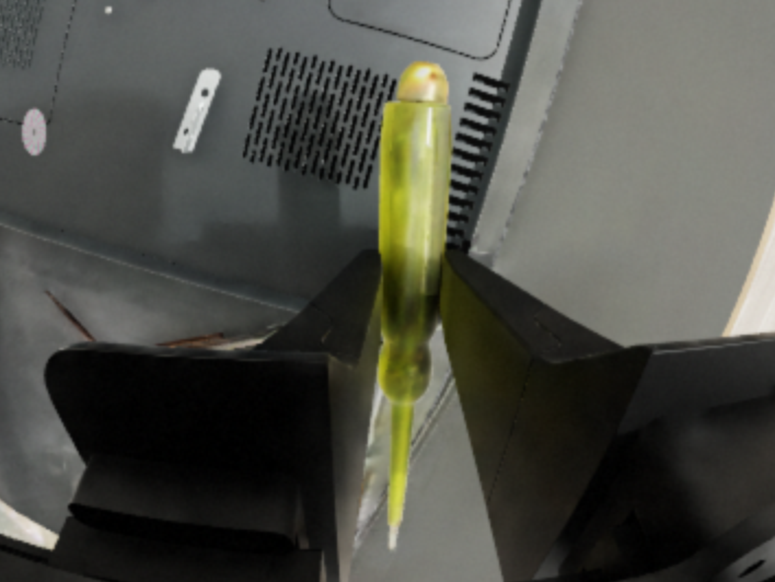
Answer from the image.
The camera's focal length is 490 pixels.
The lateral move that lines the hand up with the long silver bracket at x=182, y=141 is 6.4 cm left.
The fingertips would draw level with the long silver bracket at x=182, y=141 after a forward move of 3.9 cm.
